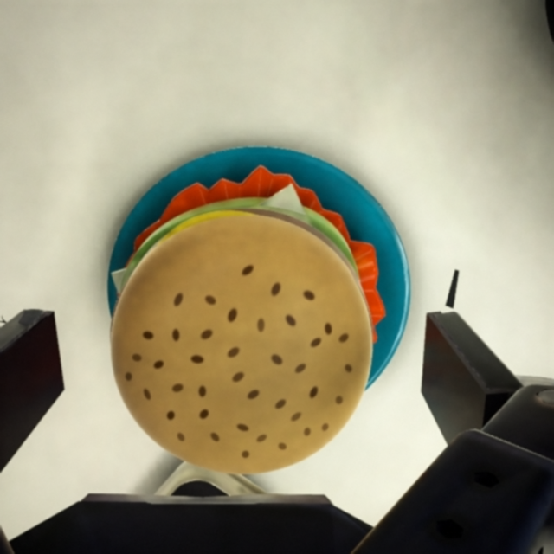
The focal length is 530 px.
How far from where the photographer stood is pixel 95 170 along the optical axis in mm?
171

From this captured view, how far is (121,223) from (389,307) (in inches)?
3.66

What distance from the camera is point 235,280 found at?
11.1 cm

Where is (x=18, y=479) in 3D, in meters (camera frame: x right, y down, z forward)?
(-0.100, 0.079, 0.204)

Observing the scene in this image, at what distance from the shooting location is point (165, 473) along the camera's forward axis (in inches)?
8.01

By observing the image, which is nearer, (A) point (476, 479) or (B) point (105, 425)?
(A) point (476, 479)

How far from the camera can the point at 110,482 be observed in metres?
0.205

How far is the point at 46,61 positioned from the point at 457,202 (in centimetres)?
13.7

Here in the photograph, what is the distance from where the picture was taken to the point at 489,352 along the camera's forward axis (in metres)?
0.098

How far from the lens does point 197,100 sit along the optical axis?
165mm

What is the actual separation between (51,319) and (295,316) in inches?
2.20

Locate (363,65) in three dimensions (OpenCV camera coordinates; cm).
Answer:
(2.6, -6.5, 16.2)

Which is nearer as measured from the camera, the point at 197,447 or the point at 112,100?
the point at 197,447

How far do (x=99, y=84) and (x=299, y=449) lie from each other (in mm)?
124

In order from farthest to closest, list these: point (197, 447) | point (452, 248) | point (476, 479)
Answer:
point (452, 248) → point (197, 447) → point (476, 479)

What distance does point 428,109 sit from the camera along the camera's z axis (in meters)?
0.165

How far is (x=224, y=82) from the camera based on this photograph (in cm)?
16.3
